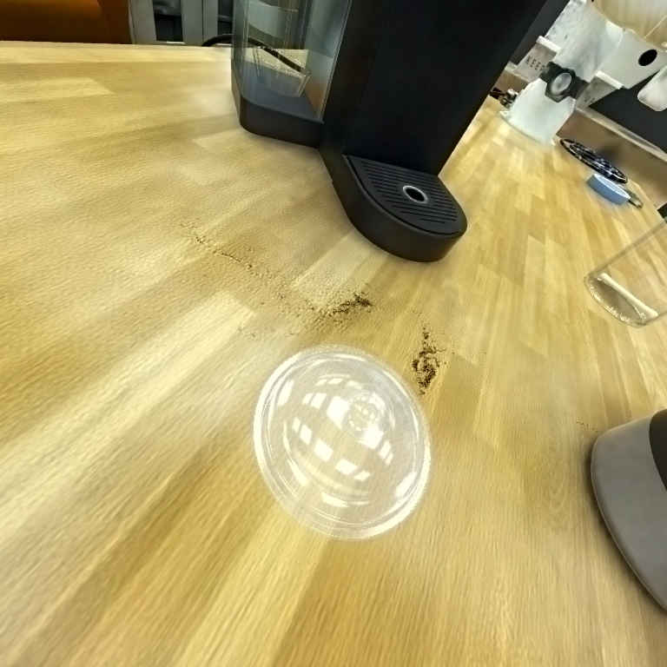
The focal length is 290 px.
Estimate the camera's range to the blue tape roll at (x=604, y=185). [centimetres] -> 67.8 cm.
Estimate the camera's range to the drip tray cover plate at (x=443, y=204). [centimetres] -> 27.6 cm.
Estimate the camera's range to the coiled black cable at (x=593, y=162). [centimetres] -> 86.0 cm.
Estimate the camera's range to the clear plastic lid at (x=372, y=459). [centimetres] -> 12.3 cm.
